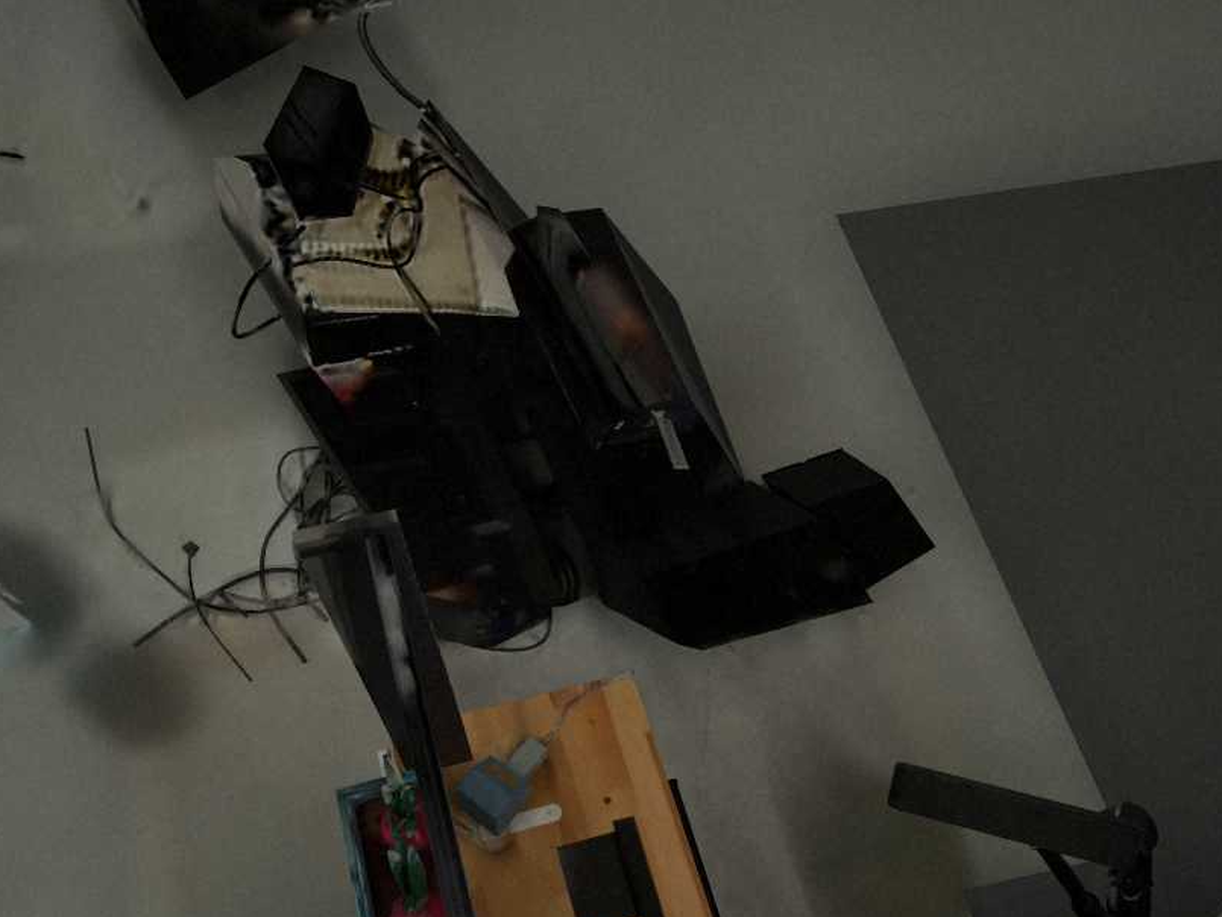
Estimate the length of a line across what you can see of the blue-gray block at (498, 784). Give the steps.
Physical size ≈ 10.7 cm
Opposite edges: (472, 818), (535, 739)
Size in pixels = sqrt((535 - 472)^2 + (818 - 739)^2) = 101 px
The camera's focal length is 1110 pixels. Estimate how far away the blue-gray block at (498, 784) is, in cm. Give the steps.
Depth = focal length * physical size / size in pixels = 1110 * 10.7 / 101 = 117.6 cm
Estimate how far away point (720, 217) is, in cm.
245.0
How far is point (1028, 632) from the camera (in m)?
1.955
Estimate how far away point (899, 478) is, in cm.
211.5
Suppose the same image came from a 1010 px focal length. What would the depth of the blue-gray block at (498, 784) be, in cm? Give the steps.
Depth = focal length * physical size / size in pixels = 1010 * 10.7 / 101 = 107.0 cm
